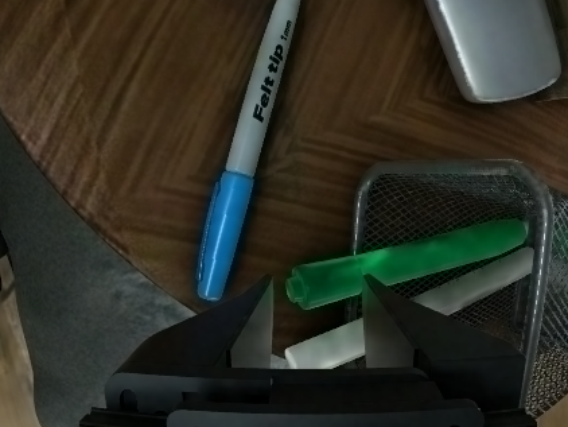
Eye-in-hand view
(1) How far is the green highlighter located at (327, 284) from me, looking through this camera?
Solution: Maybe 19cm.
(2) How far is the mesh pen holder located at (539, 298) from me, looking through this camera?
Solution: Maybe 12cm.
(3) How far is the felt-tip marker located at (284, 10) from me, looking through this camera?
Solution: Maybe 19cm.
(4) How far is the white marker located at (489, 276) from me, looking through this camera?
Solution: Maybe 22cm.
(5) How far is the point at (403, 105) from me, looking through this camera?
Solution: Maybe 22cm.
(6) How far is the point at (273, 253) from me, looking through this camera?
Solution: Maybe 20cm.
